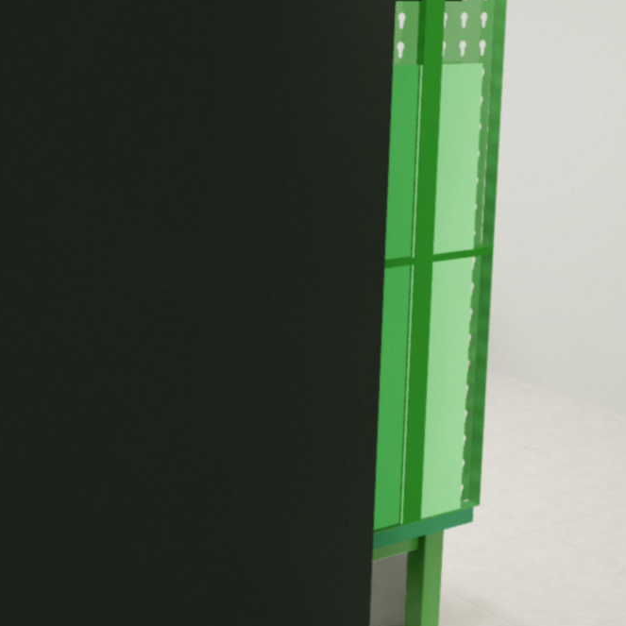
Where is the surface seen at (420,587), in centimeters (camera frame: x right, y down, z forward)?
(20.9, 53.6, 281.9)

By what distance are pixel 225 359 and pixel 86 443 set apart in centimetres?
27.0

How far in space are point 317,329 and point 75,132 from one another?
0.578 metres

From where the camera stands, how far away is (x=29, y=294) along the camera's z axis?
6.541 feet

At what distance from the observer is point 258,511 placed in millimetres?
2353

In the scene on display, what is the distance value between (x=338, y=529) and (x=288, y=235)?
544mm

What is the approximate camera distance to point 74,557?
2.138 m

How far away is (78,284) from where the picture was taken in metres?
2.043

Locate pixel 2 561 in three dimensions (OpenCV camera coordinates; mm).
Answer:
(-453, 363, 2060)

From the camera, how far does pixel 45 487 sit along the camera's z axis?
208.0cm

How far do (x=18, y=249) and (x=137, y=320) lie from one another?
0.237 m

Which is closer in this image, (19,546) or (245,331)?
(19,546)

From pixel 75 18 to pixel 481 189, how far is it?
3.235 feet

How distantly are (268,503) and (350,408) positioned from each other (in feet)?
0.721

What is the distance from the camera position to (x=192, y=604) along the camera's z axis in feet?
7.555

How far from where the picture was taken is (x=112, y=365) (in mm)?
2110

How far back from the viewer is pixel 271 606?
2415mm

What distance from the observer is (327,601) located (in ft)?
8.196

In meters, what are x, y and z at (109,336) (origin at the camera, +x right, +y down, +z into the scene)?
(-0.302, 0.035, 2.095)
